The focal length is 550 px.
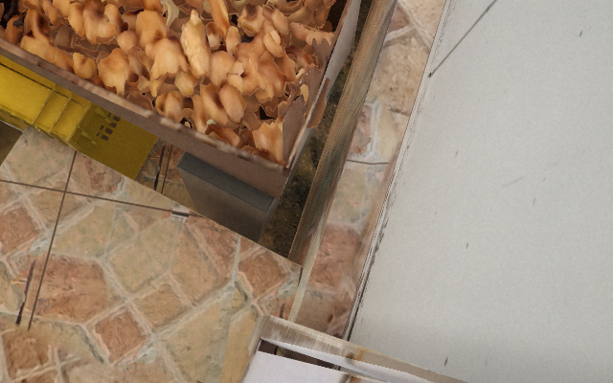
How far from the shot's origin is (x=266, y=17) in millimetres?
730

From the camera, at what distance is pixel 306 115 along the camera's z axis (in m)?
0.643

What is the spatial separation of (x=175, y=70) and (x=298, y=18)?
180 millimetres

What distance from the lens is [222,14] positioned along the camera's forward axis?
720 millimetres

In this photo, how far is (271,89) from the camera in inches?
28.37

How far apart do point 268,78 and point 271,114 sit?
6.2cm

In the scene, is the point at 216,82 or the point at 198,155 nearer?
the point at 216,82

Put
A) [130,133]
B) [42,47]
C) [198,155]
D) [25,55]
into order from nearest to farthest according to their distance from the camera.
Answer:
[25,55]
[42,47]
[198,155]
[130,133]

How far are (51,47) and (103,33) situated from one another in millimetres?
76

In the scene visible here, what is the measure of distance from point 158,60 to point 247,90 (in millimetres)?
116

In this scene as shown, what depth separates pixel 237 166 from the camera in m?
0.698

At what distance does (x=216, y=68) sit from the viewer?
70.7 cm

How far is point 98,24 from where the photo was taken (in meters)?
0.671

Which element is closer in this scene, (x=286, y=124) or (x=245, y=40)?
(x=286, y=124)

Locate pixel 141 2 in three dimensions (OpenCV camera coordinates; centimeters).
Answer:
(-20.9, -23.9, 69.5)

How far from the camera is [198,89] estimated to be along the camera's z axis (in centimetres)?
71.5

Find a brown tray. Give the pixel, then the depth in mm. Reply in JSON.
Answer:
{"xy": [269, 184], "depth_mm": 724}

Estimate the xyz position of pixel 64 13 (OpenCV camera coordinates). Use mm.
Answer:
(-293, -215, 666)
